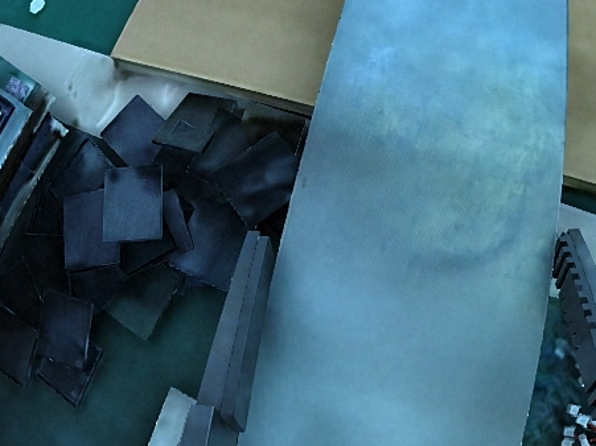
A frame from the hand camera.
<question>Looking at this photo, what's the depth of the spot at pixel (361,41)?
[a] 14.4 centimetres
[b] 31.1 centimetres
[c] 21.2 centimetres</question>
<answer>[a]</answer>
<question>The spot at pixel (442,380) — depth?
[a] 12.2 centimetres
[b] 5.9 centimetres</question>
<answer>[a]</answer>
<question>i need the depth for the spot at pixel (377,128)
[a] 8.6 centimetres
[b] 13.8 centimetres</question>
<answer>[b]</answer>
